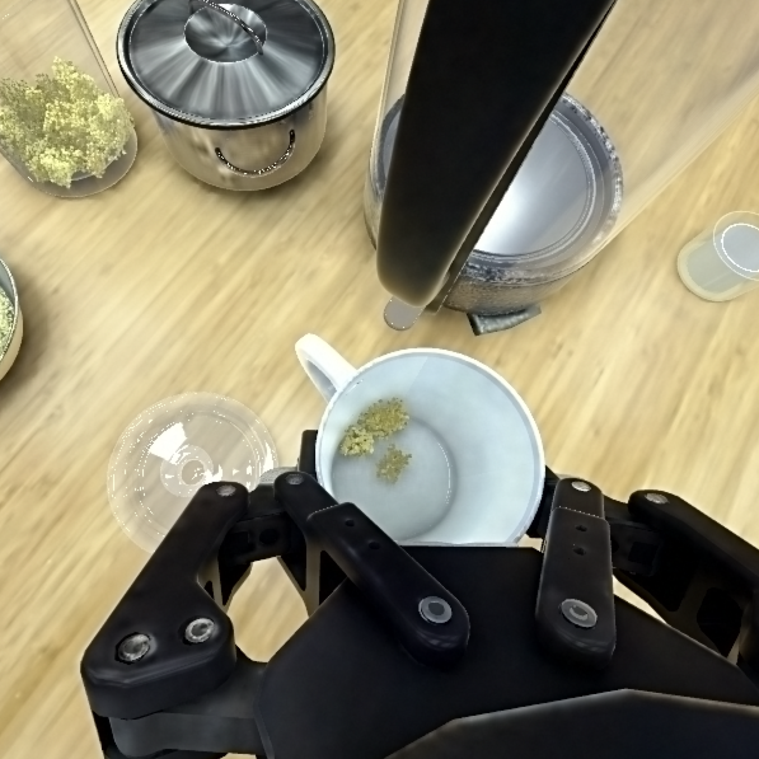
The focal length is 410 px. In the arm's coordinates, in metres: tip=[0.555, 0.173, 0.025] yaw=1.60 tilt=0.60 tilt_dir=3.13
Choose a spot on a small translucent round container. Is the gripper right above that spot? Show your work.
Small translucent round container: pixel (704, 271)
Going straight down, the gripper lands at: (393, 453)
Error right in the picture ~ 0.211 m
Error up in the picture ~ 0.126 m
Picture right, in the arm's axes = (cos(yaw), sin(yaw)) = (cos(1.60), sin(1.60)) = (-0.029, 1.000)
Picture up, in the arm's axes = (-sin(yaw), cos(yaw)) = (-1.000, -0.029)
Move = error right * picture right + error up * picture up = 0.211 * (-0.029, 1.000) + 0.126 * (-1.000, -0.029) = (-0.132, 0.207) m
Goal = tip + move = (0.555, 0.173) + (-0.132, 0.207) = (0.423, 0.380) m
Distance to move = sqrt((-0.132)**2 + 0.207**2) = 0.246 m
Lined up (within 0.02 m)? 0.246 >= 0.02, so no
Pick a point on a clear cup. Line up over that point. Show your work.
Clear cup: pixel (31, 99)
Going straight down, the gripper lands at: (393, 453)
Error right in the picture ~ -0.187 m
Error up in the picture ~ 0.175 m
Picture right, in the arm's axes = (cos(yaw), sin(yaw)) = (cos(1.60), sin(1.60)) = (-0.029, 1.000)
Picture up, in the arm's axes = (-sin(yaw), cos(yaw)) = (-1.000, -0.029)
Move = error right * picture right + error up * picture up = -0.187 * (-0.029, 1.000) + 0.175 * (-1.000, -0.029) = (-0.170, -0.192) m
Goal = tip + move = (0.555, 0.173) + (-0.170, -0.192) = (0.385, -0.019) m
Distance to move = sqrt((-0.170)**2 + (-0.192)**2) = 0.256 m
Lined up already (within 0.02 m)? 0.256 >= 0.02, so no
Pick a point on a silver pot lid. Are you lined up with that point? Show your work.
Silver pot lid: pixel (258, 27)
Going straight down, the gripper lands at: (393, 453)
Error right in the picture ~ -0.076 m
Error up in the picture ~ 0.238 m
Picture right, in the arm's axes = (cos(yaw), sin(yaw)) = (cos(1.60), sin(1.60)) = (-0.029, 1.000)
Picture up, in the arm's axes = (-sin(yaw), cos(yaw)) = (-1.000, -0.029)
Move = error right * picture right + error up * picture up = -0.076 * (-0.029, 1.000) + 0.238 * (-1.000, -0.029) = (-0.236, -0.083) m
Goal = tip + move = (0.555, 0.173) + (-0.236, -0.083) = (0.319, 0.090) m
Distance to move = sqrt((-0.236)**2 + (-0.083)**2) = 0.250 m
Lined up (within 0.02 m)? 0.250 >= 0.02, so no
